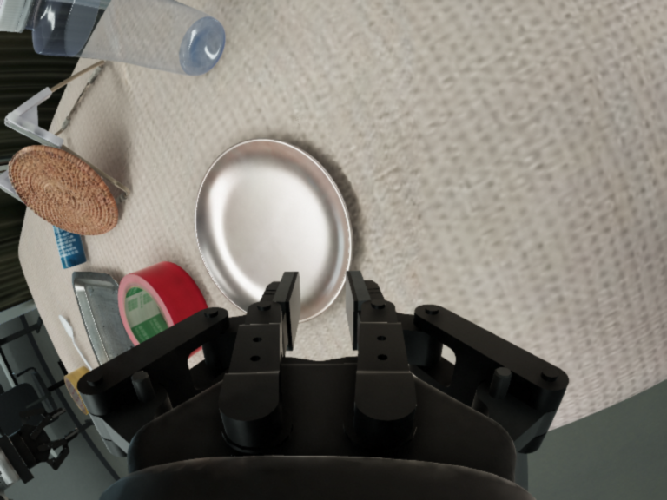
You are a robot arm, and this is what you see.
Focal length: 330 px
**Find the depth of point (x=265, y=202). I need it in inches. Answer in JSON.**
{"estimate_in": 9.4}

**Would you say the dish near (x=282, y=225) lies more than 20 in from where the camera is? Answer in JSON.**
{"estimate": false}

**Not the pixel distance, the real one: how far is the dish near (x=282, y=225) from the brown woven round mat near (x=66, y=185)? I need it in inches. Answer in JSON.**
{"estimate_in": 10.0}

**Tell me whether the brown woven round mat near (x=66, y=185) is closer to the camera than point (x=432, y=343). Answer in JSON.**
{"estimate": false}

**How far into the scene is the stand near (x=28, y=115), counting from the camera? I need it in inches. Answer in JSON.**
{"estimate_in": 8.0}

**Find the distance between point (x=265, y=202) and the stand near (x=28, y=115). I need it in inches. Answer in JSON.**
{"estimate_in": 10.3}

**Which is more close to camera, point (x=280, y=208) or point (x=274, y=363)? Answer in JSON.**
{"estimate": "point (x=274, y=363)"}

